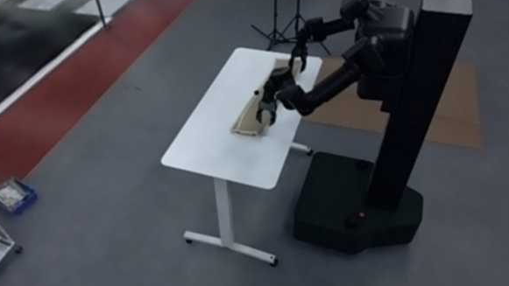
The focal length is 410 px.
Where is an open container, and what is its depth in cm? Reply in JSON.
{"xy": [12, 207], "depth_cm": 293.9}
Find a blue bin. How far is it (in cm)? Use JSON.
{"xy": [29, 201], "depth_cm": 296.4}
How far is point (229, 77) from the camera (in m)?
2.551
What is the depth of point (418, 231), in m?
2.586
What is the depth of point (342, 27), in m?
2.215
